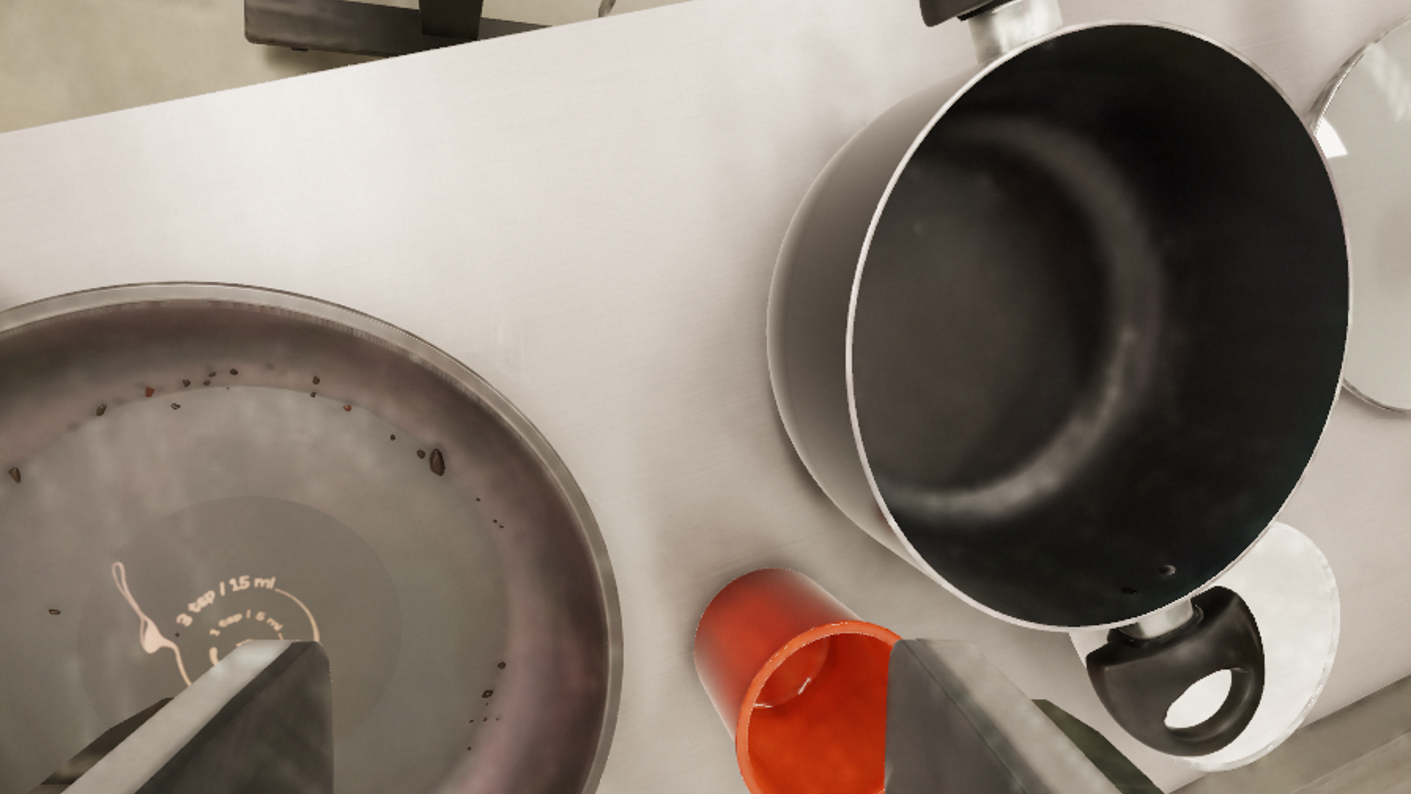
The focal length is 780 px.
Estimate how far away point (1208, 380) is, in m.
0.397
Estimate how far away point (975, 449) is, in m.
0.421
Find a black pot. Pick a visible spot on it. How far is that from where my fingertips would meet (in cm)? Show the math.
Where the fingertips would meet: at (610, 712), depth ≈ 8.1 cm
Black pot: at (1051, 284), depth ≈ 42.0 cm
Ahead = object depth - fingertip depth = 42.0 - 8.1 = 33.9 cm
Right of the fingertips ≈ 22.3 cm
Down from the fingertips ≈ -7.8 cm
Distance = √(ahead² + right² + down²) = √(33.9² + 22.3² + (-7.8)²) = 41.3 cm
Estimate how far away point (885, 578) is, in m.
0.419
